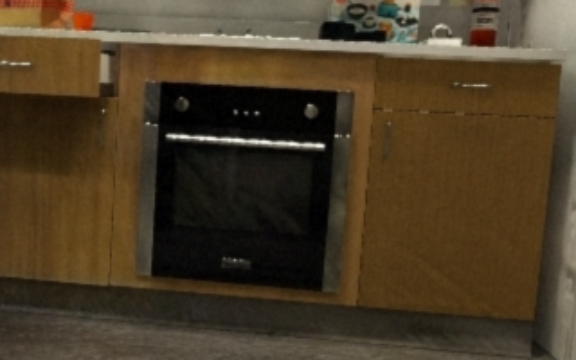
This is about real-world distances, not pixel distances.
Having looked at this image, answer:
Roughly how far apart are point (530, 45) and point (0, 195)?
1.78 meters

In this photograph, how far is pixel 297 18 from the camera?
2.86 meters

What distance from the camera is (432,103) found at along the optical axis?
7.542 feet

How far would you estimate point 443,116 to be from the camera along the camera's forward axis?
2305mm

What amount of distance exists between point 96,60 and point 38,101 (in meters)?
0.40

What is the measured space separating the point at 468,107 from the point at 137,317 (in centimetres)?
113.7

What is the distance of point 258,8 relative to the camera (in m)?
2.85

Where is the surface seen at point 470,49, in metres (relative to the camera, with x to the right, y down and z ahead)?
(0.486, -0.359, 2.268)

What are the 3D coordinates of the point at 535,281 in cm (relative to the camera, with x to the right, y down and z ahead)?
(67.9, 28.7, 237.3)

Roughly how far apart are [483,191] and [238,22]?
1.06 metres

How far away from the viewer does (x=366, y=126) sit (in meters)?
2.30

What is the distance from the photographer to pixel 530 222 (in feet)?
7.72

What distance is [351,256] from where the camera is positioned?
2337mm

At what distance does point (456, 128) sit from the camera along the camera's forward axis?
2.31m
